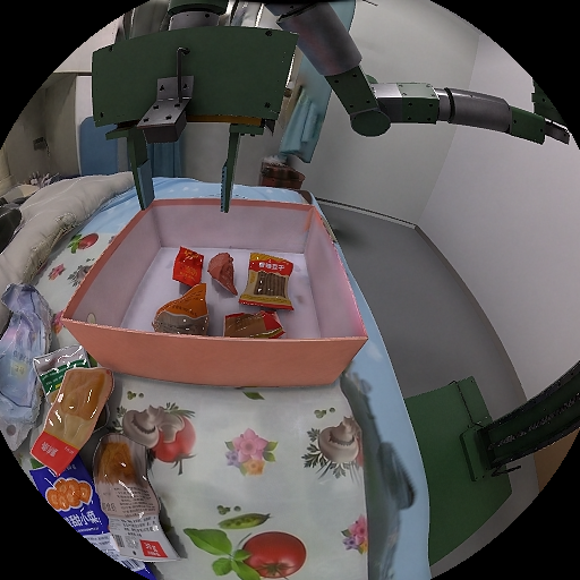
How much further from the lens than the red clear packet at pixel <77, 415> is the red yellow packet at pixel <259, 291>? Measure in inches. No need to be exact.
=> 9 in
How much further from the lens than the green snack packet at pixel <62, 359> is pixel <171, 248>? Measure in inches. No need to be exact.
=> 9 in
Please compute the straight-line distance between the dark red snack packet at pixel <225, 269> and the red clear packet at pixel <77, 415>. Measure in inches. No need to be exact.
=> 12 in
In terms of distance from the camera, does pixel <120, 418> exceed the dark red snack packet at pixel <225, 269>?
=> No
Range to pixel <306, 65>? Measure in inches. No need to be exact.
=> 28 in
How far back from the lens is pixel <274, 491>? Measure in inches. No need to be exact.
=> 7 in
